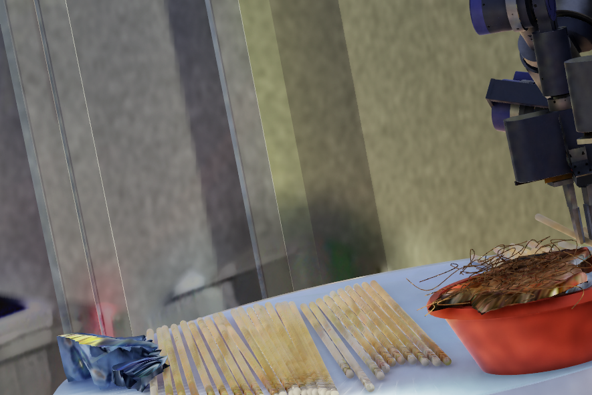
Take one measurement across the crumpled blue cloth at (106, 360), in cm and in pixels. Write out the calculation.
Actual span ≈ 6.6 cm
Endpoints: (105, 388), (107, 336)
Apparent span = √((107 - 105)² + (388 - 336)²) = 52 px
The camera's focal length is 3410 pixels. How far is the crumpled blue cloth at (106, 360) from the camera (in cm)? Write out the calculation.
Depth = focal length · actual span / apparent span = 3410 · 6.6 / 52 = 432.8 cm
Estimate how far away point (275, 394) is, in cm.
404.8
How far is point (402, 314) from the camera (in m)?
4.39
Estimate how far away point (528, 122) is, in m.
4.43
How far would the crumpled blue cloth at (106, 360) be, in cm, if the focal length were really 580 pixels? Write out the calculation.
Depth = focal length · actual span / apparent span = 580 · 6.6 / 52 = 73.6 cm
